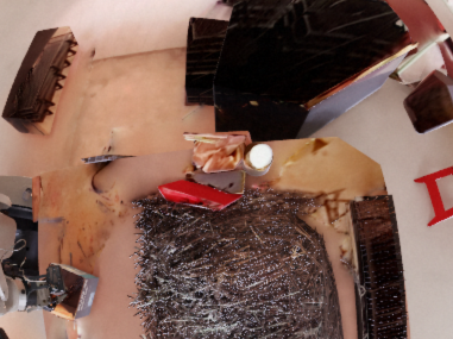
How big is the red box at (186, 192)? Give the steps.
True size ≈ 23.2 cm
Edges: (158, 187), (234, 202)
Size in the image = √((234 − 158)² + (202 − 187)²) = 77 px
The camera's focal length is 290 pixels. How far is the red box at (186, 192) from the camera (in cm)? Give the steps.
Distance from the camera = focal length × true size ÷ size in the image = 290 × 23.2 ÷ 77 = 87.4 cm
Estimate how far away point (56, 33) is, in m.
1.406
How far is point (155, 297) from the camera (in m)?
0.693
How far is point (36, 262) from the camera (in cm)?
105.7
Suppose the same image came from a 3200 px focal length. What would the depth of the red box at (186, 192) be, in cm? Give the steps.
Distance from the camera = focal length × true size ÷ size in the image = 3200 × 23.2 ÷ 77 = 964.2 cm
